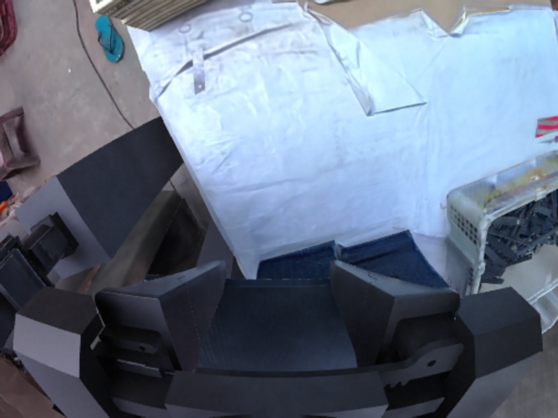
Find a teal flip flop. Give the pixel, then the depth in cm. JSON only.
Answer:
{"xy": [117, 50], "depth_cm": 92.7}

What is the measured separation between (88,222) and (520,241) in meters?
0.840

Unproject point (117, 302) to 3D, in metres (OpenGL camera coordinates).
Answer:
(-0.056, -0.032, -0.079)

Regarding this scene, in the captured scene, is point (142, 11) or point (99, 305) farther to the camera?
point (142, 11)

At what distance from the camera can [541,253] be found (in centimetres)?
54.9

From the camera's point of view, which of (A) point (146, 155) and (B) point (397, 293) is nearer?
(B) point (397, 293)

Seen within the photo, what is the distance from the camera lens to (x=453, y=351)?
63 millimetres

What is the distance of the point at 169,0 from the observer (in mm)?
275

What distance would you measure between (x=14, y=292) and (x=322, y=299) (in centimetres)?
29.0

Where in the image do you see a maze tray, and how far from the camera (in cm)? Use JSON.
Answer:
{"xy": [126, 4], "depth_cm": 23.3}

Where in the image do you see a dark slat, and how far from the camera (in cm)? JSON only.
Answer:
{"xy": [517, 220], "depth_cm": 44.8}

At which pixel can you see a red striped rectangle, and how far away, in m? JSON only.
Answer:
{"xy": [549, 122], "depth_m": 0.426}

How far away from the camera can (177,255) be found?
1083 mm

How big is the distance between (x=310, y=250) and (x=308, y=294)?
40.2cm

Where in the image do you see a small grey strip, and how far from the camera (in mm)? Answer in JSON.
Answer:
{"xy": [199, 81], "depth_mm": 395}

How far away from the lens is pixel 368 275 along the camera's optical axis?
4.30 inches

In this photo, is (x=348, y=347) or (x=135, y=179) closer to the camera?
(x=348, y=347)

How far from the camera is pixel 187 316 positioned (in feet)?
0.322

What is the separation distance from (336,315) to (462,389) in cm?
10.8

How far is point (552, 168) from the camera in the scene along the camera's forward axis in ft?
1.320

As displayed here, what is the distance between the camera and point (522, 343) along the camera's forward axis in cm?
5.3

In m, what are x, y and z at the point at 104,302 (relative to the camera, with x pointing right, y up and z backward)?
(-0.062, -0.033, -0.079)
